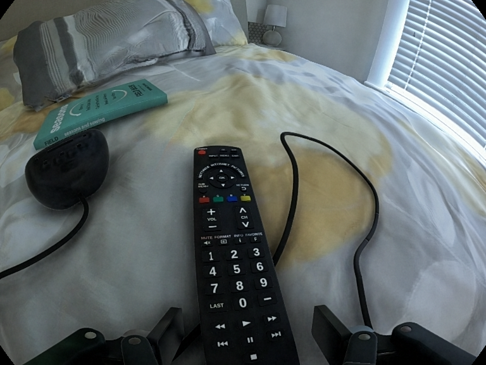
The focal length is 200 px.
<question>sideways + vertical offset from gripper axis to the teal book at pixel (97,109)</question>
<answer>Left: 23.0 cm; up: 21.3 cm</answer>
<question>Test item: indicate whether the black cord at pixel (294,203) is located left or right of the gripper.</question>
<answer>Right</answer>
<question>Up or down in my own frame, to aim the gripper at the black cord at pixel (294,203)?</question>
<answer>Up</answer>
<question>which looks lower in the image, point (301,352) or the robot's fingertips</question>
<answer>Point (301,352)</answer>
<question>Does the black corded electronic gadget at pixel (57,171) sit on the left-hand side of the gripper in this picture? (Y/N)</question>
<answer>Y</answer>
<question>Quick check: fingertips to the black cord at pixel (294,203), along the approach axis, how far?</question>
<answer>5.4 cm</answer>
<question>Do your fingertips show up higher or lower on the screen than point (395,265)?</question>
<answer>Lower</answer>
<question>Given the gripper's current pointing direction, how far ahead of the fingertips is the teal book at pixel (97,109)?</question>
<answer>10.8 cm</answer>
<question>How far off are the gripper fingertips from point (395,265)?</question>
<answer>14.8 cm</answer>
